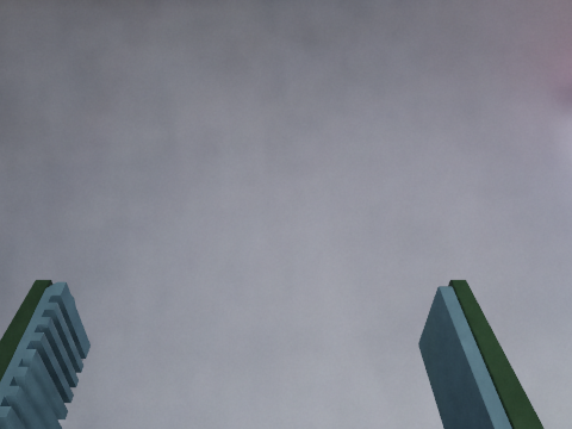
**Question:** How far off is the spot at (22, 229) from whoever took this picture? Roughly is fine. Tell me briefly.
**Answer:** Its depth is about 0.48 m.

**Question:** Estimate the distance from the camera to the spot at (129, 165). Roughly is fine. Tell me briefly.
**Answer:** Looks like 0.50 m.

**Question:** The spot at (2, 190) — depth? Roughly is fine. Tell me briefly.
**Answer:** That's 0.49 m.

